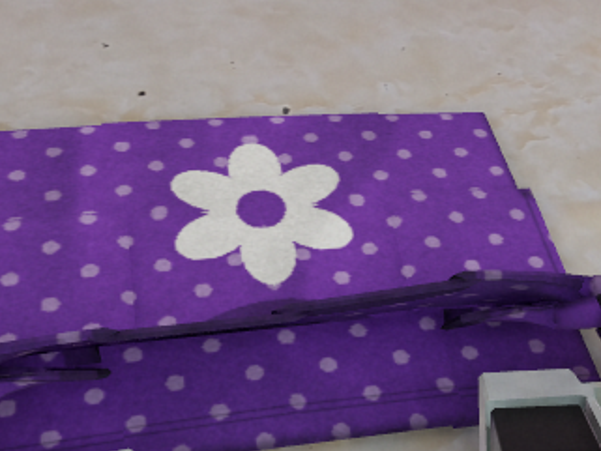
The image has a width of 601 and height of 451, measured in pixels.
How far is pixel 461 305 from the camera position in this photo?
0.380m

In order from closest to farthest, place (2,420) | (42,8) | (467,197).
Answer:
(2,420), (467,197), (42,8)

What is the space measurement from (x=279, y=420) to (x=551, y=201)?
0.735 feet

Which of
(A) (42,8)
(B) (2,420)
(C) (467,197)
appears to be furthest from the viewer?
(A) (42,8)

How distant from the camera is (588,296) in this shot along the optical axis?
0.329 m

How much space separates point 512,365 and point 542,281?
0.059 metres

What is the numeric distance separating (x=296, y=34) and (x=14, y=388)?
335 mm

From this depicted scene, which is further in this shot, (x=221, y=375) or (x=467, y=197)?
(x=467, y=197)

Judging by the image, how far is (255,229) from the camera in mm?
413

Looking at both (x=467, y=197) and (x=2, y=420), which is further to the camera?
(x=467, y=197)

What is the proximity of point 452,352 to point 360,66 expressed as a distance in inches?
9.54

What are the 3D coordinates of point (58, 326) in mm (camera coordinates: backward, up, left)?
(-359, -47, 110)

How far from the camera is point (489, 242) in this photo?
0.409 meters

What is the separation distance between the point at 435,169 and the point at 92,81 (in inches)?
8.85

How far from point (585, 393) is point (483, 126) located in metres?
0.285

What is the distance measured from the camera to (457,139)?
1.551 feet

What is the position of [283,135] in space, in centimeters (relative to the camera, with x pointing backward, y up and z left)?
(-46.6, 5.4, 0.9)

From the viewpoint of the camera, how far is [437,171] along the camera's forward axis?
1.477 feet

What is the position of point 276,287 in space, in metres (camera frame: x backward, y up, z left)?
(-0.387, -0.032, 0.012)

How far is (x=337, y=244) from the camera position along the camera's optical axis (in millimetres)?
408

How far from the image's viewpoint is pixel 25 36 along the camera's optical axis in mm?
531

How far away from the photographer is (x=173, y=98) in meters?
0.498

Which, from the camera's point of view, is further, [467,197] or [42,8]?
[42,8]
